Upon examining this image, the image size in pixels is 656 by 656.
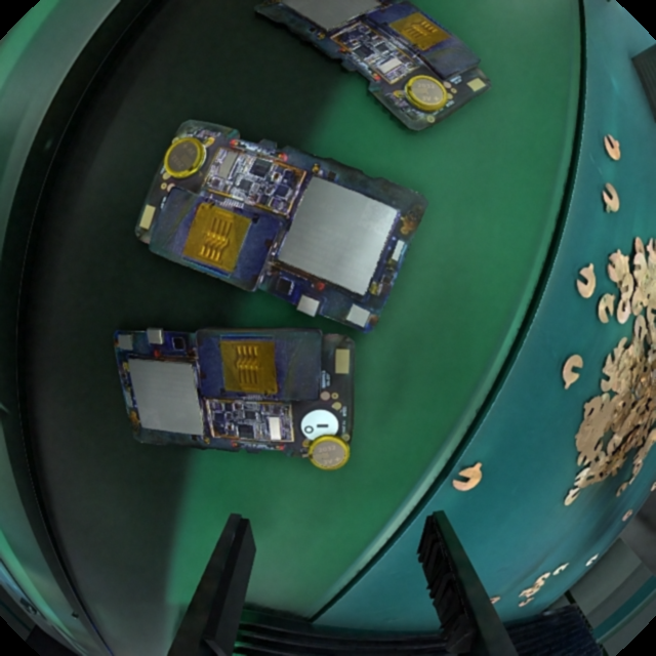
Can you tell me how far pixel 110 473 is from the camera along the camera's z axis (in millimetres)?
159

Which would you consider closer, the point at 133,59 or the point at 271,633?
the point at 133,59

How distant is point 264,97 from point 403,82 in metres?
0.069

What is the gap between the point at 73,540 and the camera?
18.5 centimetres

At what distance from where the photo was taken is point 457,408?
14.7 centimetres

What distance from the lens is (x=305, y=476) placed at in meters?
0.155

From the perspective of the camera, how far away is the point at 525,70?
108 mm

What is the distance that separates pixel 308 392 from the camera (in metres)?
0.134

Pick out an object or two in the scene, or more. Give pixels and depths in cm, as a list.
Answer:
- yellow rimmed round module [334, 456]: 14.2 cm
- dark circuit board [315, 381]: 13.3 cm

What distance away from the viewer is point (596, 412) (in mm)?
139

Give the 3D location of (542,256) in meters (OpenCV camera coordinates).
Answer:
(0.116, -0.039, 0.131)

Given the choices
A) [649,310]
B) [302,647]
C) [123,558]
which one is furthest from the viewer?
[123,558]

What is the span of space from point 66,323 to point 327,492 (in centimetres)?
19.3

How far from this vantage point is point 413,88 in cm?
10.7

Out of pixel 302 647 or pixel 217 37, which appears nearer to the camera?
pixel 217 37

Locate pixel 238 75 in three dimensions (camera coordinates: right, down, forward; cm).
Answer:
(-4.7, -13.2, 11.3)

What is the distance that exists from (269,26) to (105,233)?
15.0 cm

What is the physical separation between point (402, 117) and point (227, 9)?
0.136 metres
